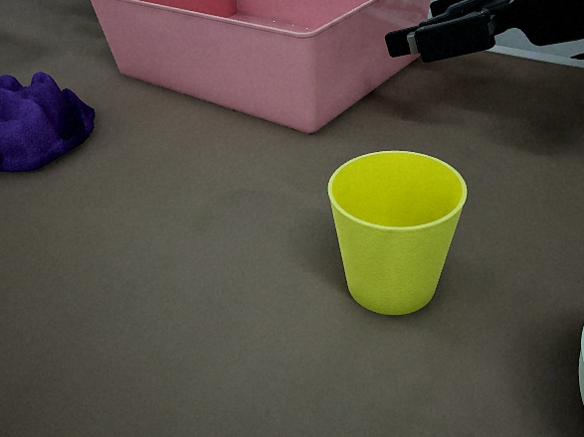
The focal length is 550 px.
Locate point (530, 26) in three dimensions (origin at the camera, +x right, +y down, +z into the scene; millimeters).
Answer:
(185, -149, 429)

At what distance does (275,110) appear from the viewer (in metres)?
0.53

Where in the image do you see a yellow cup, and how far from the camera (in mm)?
(390, 251), 299 mm

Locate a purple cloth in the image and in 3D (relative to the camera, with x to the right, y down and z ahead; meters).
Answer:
(39, 119), at (-0.235, -0.092, 0.509)

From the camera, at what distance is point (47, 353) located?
339mm

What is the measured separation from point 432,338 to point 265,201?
182 millimetres

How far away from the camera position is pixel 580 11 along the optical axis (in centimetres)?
40.2

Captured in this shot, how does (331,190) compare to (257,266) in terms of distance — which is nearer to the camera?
(331,190)

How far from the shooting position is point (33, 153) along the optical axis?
50.6cm

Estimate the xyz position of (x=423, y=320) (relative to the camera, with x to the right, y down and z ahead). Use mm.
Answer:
(81, 63, 338)

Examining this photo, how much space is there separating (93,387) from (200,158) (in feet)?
0.81

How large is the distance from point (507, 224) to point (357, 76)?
22.5cm

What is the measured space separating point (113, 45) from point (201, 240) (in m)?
0.35

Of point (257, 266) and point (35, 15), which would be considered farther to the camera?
point (35, 15)

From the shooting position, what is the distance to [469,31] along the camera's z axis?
1.390ft

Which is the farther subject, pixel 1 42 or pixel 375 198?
pixel 1 42

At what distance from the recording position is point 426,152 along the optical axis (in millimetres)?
487

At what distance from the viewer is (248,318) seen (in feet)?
1.15

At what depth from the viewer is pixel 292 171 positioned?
1.572 ft
